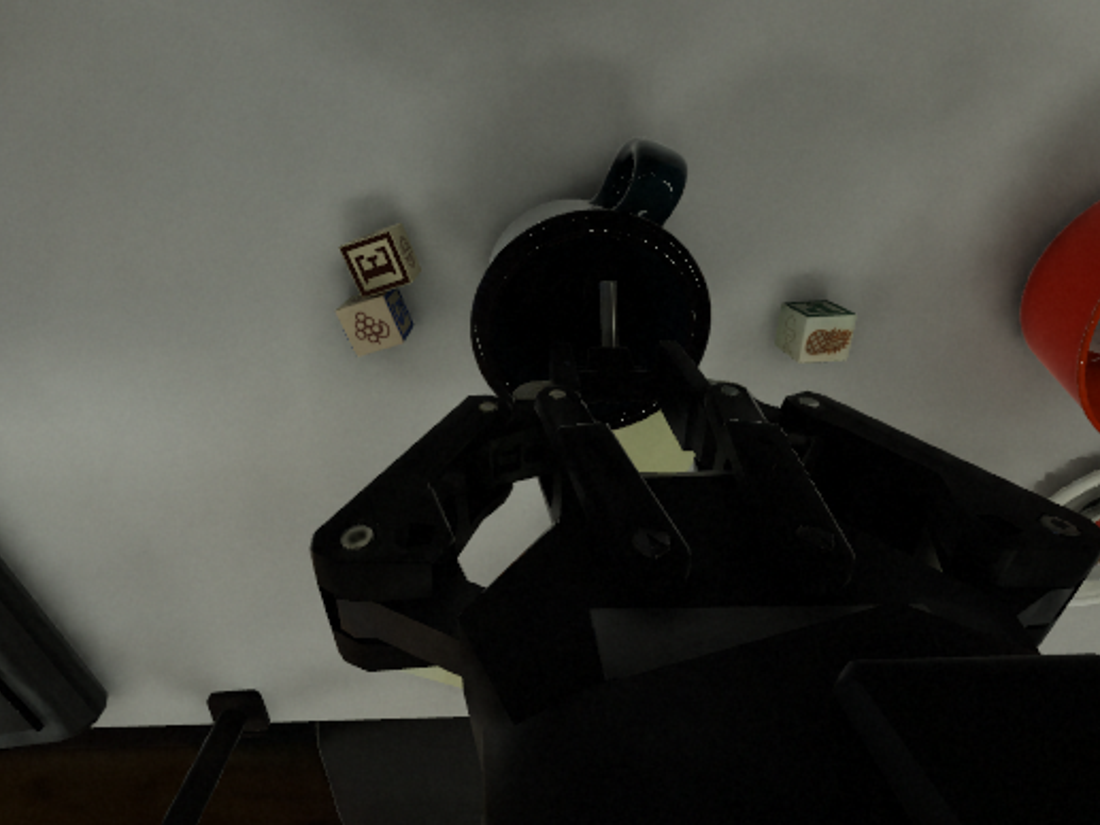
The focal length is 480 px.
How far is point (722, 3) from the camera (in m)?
0.237
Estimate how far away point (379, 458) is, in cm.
33.8
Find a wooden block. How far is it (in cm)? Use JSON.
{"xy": [373, 330], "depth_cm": 26.8}
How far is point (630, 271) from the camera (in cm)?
27.4
